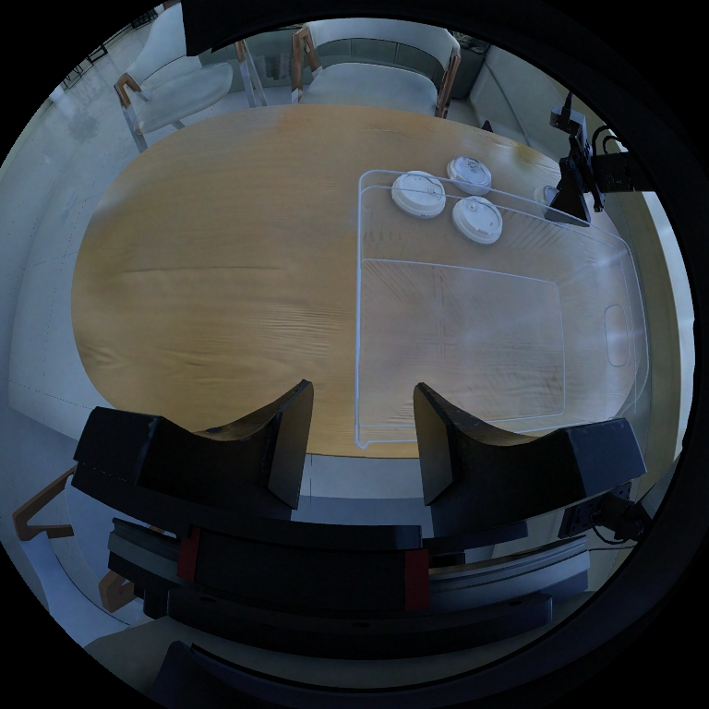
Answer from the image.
lens-to-clear bin at 430,313 distance:
0.337 m
the chair at 200,94–the clear bin at 430,313 distance:
1.097 m
larger camera distance point 322,221 or the chair at 200,94:
The chair at 200,94
which farther point 620,324 vs point 388,488:
Point 388,488
